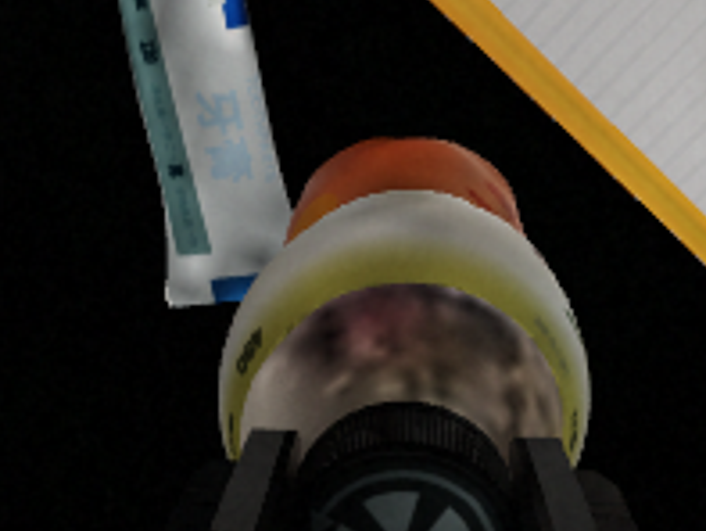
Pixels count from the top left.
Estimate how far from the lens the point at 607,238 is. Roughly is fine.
37 centimeters
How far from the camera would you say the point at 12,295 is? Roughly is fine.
38 centimeters
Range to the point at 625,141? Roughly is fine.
36 centimeters
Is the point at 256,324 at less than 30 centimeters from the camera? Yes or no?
Yes
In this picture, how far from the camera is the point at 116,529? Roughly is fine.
40 centimeters
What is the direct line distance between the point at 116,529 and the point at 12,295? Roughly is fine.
9 centimeters
